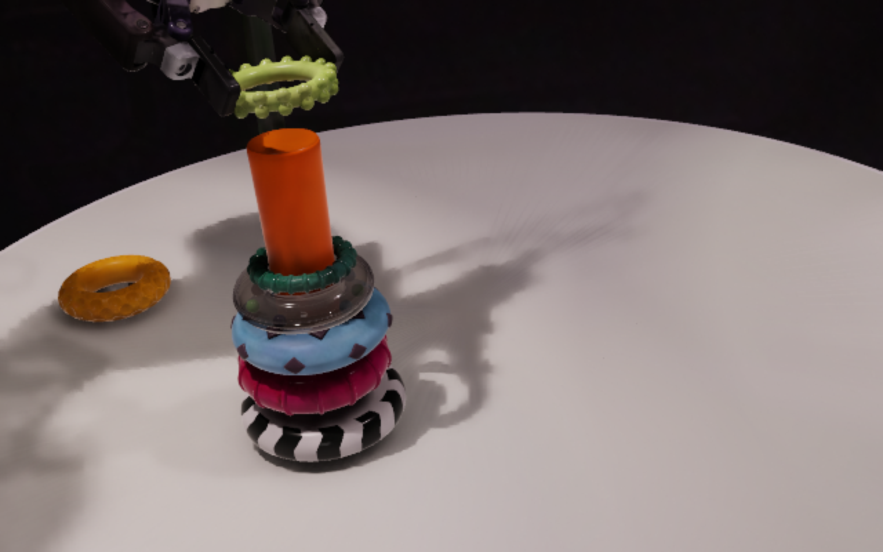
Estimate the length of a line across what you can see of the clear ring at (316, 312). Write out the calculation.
Real size ≈ 8.0 cm
Edge pixels: (234, 305), (373, 288)
Size in the image = √((373 - 234)² + (305 - 288)²) = 140 px
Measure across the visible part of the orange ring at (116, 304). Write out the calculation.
Real size ≈ 8.7 cm
Edge pixels: (58, 302), (169, 274)
Size in the image = √((169 - 58)² + (302 - 274)²) = 114 px
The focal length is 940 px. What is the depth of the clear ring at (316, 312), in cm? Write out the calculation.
Depth = focal length × real size / size in the image = 940 × 8.0 / 140 = 53.7 cm
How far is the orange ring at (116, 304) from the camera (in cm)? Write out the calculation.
Depth = focal length × real size / size in the image = 940 × 8.7 / 114 = 71.7 cm
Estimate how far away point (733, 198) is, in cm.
86.4
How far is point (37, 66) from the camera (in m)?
1.54
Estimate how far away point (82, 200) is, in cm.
166.2
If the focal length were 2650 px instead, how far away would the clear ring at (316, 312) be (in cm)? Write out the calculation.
Depth = focal length × real size / size in the image = 2650 × 8.0 / 140 = 151.4 cm
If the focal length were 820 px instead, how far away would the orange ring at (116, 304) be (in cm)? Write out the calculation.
Depth = focal length × real size / size in the image = 820 × 8.7 / 114 = 62.6 cm
